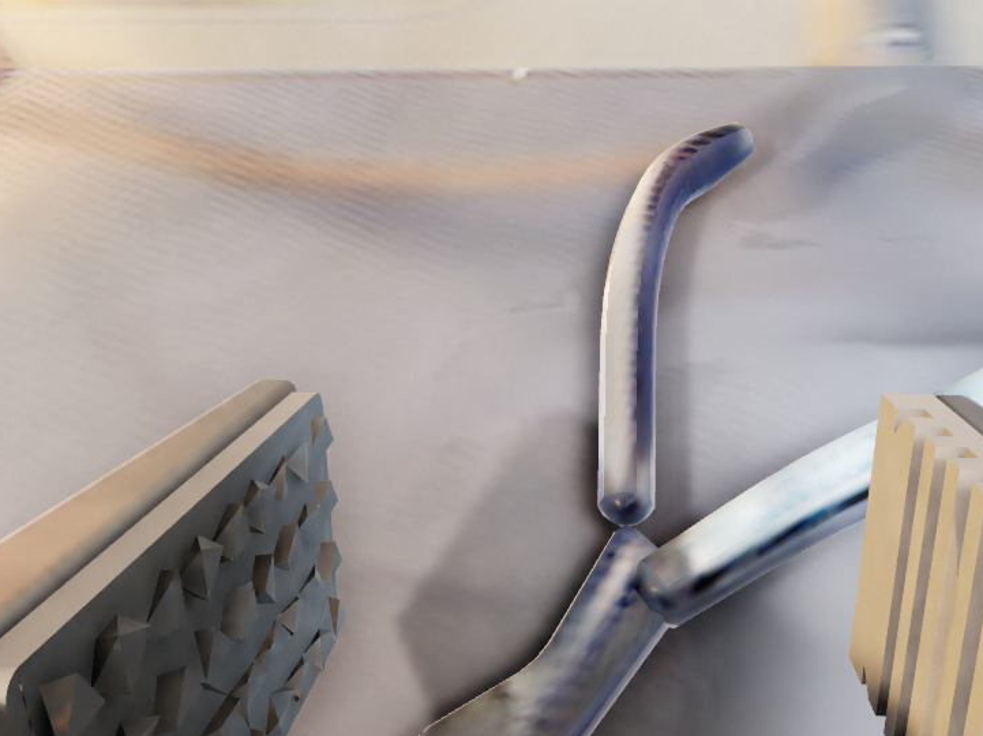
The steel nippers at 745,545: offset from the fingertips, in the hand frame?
right: 1.3 centimeters; down: 0.8 centimeters; forward: 1.1 centimeters
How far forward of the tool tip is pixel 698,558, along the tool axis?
1.0 centimeters
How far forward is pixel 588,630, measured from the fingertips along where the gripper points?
0.6 centimeters
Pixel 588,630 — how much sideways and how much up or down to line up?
left: 0.2 centimeters; down: 1.4 centimeters
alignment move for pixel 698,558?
right: 0.9 centimeters; down: 0.8 centimeters
